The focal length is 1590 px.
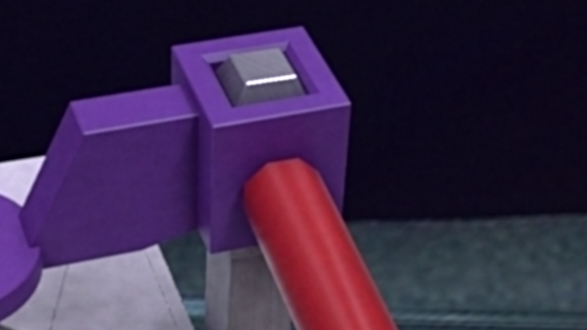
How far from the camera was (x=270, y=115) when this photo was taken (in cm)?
28.0

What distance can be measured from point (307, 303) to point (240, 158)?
3.4 centimetres

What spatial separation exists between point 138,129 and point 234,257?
0.03m

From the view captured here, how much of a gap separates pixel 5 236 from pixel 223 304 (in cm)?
4.8

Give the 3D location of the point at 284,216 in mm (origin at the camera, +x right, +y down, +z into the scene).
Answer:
(-2, 9, 275)

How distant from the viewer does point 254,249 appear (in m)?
0.30

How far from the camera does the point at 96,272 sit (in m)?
0.34

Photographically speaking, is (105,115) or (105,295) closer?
(105,115)

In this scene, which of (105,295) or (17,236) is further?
(105,295)

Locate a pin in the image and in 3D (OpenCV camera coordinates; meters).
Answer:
(287, 208), at (-0.001, 0.008, 0.275)

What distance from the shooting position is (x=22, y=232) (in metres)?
0.29

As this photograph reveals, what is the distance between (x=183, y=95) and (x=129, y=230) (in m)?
0.03

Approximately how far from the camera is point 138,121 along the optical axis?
0.28 meters

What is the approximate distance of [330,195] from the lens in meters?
0.30

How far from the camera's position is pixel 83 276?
0.34 m

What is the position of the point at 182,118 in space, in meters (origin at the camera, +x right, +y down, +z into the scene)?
(-0.020, -0.008, 0.284)

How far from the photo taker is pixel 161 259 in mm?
349
